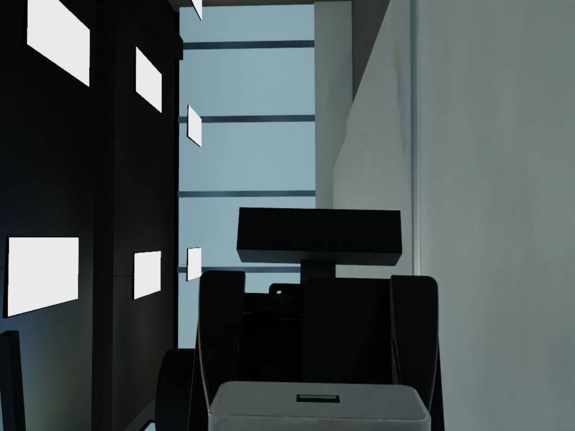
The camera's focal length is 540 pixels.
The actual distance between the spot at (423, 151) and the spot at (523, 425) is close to 0.458 meters.
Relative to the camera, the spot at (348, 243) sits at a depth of 0.296 meters.
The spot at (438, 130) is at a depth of 0.710 meters.
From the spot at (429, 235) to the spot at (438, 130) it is 0.153 meters.
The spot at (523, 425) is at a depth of 0.435 meters.
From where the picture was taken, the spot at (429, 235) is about 0.771 meters away.
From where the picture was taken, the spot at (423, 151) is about 0.808 meters away.
